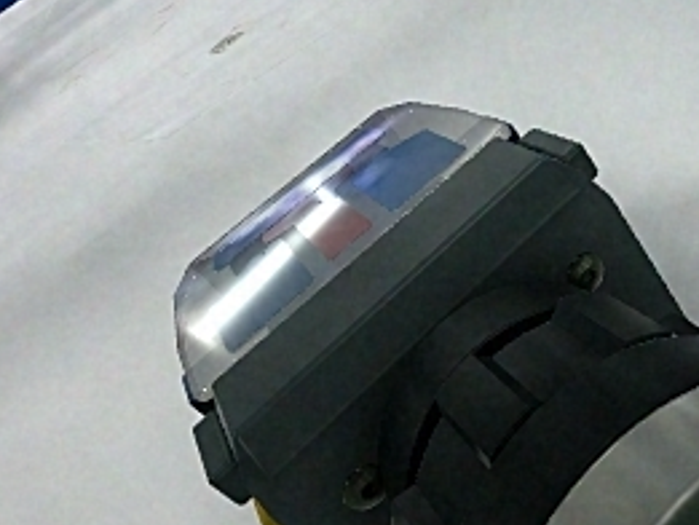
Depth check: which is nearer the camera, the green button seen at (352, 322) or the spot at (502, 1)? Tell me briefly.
Closer: the green button seen at (352, 322)
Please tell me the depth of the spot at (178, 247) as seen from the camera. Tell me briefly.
Approximately 0.201 metres.
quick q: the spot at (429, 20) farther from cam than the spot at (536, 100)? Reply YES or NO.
YES
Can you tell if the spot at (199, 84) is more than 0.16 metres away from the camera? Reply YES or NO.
YES
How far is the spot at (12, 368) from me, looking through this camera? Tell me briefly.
Roughly 0.207 metres.
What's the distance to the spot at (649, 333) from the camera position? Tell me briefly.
Roughly 0.049 metres.
